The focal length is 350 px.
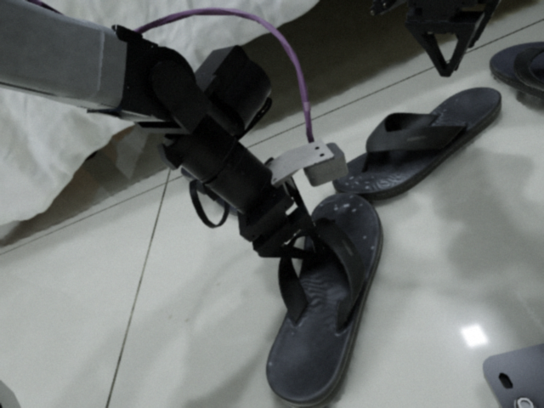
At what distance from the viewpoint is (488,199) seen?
1.311 ft

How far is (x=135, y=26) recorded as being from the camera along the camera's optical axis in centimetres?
57.7

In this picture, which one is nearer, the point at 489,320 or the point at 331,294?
the point at 489,320

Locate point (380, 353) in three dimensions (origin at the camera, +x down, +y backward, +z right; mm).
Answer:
(142, -330, 103)

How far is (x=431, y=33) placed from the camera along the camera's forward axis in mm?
353

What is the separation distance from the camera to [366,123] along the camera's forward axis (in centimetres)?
60.7

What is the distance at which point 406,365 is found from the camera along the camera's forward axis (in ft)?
1.029

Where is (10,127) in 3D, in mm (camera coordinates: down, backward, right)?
(-149, -680, -512)

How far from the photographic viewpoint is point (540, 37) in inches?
22.61

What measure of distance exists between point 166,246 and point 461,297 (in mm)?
449

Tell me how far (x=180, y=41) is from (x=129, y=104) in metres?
0.386

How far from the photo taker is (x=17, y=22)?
0.681 feet

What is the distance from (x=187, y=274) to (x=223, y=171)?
0.248 meters

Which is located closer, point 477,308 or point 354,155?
point 477,308

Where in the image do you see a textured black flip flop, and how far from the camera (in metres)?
(329, 309), 0.367 metres

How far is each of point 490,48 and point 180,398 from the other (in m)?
0.726

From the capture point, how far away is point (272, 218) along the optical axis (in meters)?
0.342

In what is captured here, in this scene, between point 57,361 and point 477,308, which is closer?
point 477,308
